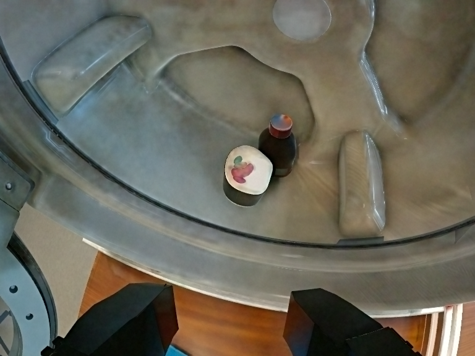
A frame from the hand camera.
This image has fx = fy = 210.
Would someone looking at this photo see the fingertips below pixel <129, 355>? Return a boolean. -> False
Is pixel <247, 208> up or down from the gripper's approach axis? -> Up
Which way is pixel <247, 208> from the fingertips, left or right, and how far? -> Right by 1.0 cm
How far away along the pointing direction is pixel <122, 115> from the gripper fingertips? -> 5.1 cm
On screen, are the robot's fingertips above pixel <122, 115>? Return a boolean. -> False
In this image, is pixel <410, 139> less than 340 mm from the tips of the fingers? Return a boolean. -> True
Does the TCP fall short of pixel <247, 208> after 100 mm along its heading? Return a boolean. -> False
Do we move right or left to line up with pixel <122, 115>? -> Left
